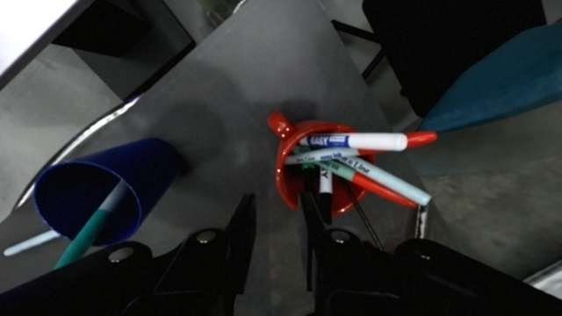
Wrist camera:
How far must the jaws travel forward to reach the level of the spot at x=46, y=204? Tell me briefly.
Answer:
5.5 cm more.
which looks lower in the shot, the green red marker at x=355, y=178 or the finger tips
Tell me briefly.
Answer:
The finger tips are lower in the shot.
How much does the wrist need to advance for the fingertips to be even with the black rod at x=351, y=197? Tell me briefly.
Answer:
Approx. 9.4 cm.
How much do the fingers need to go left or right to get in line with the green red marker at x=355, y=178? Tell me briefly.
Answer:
Just about 7.1 cm to the right.
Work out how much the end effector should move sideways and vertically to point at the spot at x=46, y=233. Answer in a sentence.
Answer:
The move is 30.0 cm to the left and 10.0 cm down.
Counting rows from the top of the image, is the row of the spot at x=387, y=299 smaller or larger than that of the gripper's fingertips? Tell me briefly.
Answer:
The row number is larger for the spot at x=387, y=299.
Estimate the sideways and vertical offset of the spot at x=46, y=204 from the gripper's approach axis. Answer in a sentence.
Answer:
To center the spot at x=46, y=204 on the tool axis, the gripper moves 17.9 cm to the left and 2.0 cm down.
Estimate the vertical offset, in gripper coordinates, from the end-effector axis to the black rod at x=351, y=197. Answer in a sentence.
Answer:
For the arm to point straight at the black rod at x=351, y=197, its up/down shift in the gripper frame is 3.0 cm down.
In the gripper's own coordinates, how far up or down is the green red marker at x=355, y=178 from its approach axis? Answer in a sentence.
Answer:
The up/down offset of the green red marker at x=355, y=178 from the tool axis, in gripper coordinates, is 1.0 cm down.
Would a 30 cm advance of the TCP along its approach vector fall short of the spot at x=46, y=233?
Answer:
no
